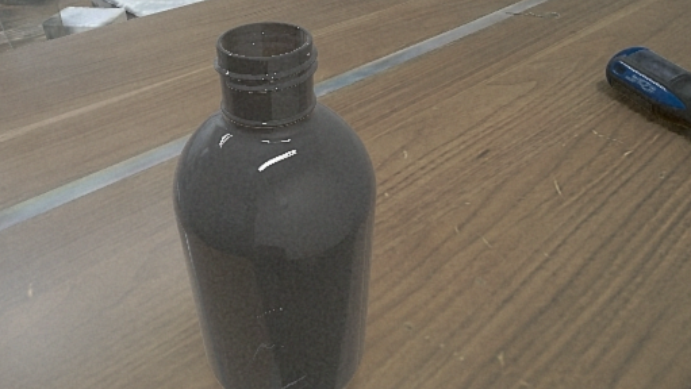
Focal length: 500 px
Estimate the real-world distance between the spot at (x=30, y=235) and the grey bottle located at (x=253, y=208). A rough figure will do.
Answer:
about 20 cm
Give me the range from the camera to the grey bottle located at (x=253, y=208). A rough figure will do.
Answer:
about 12 cm
In three-dimensional space, how far apart are the spot at (x=632, y=2) and the spot at (x=422, y=318)? A rough figure will do.
Answer:
about 50 cm
how far is the spot at (x=480, y=53) from the spot at (x=544, y=291) in real life
A rough figure will do.
Answer:
about 27 cm
How far back from the lens is the spot at (x=417, y=101)? A rough figure will do.
Answer:
about 38 cm
How far does the spot at (x=30, y=235) lie from the point of view of this shot? A rough figure will do.
Answer:
about 26 cm
Range to the spot at (x=30, y=142)? A rough figure will do.
Answer:
about 33 cm
